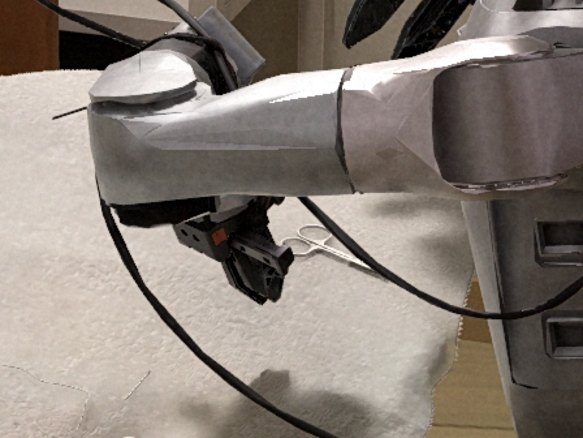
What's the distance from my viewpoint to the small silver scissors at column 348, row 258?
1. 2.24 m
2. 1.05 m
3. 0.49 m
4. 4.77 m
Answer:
1
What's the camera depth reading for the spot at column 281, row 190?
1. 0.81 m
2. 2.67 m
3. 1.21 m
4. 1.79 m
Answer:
4
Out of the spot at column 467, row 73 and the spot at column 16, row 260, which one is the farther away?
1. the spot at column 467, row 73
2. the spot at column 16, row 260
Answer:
2
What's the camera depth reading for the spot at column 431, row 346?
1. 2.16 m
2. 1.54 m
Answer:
1
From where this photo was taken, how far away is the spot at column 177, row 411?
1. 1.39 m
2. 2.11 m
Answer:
2
